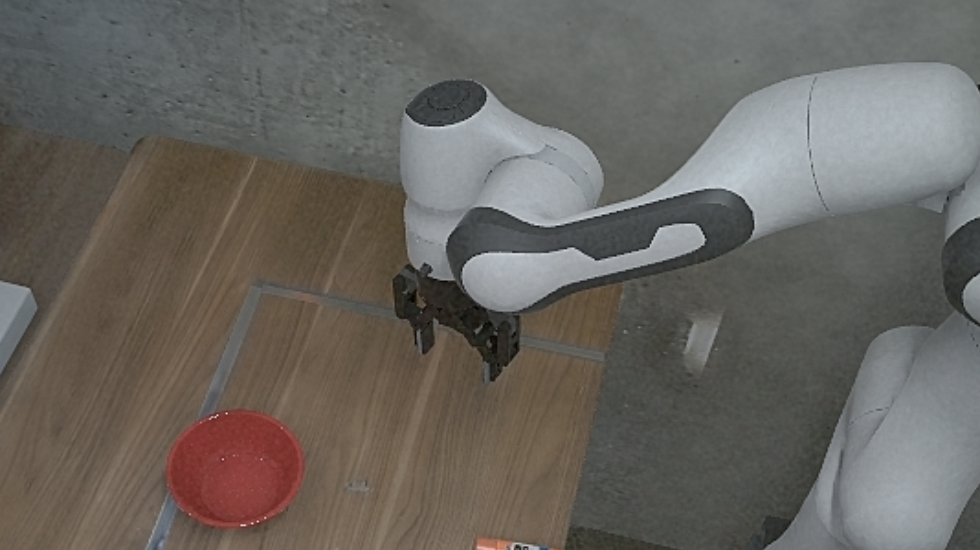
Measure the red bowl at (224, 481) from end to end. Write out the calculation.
Actual size ~ 16.3 cm
Edges: (165, 468), (304, 468)
Size in pixels = 304 - 165 = 139 px
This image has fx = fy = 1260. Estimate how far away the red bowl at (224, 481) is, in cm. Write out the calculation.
Distance = focal length * actual size / size in pixels = 1260 * 16.3 / 139 = 147.8 cm
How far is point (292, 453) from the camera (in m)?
1.52
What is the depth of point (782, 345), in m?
1.93
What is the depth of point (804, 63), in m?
1.49
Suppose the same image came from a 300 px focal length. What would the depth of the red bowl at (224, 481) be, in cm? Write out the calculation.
Distance = focal length * actual size / size in pixels = 300 * 16.3 / 139 = 35.2 cm
